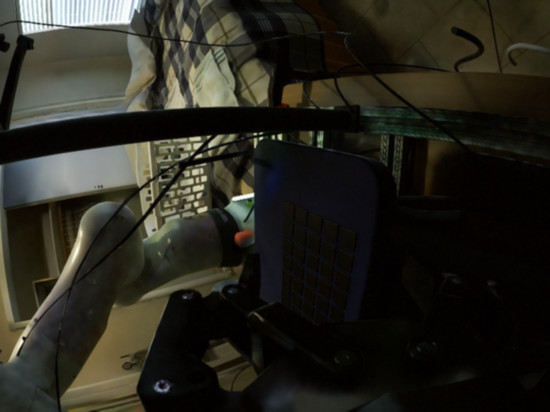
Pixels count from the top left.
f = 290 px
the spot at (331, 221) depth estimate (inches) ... 8.9
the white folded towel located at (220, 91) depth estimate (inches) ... 34.0
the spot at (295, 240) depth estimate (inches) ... 10.6
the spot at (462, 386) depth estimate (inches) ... 1.4
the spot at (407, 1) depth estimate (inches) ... 35.5
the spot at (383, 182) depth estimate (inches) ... 7.2
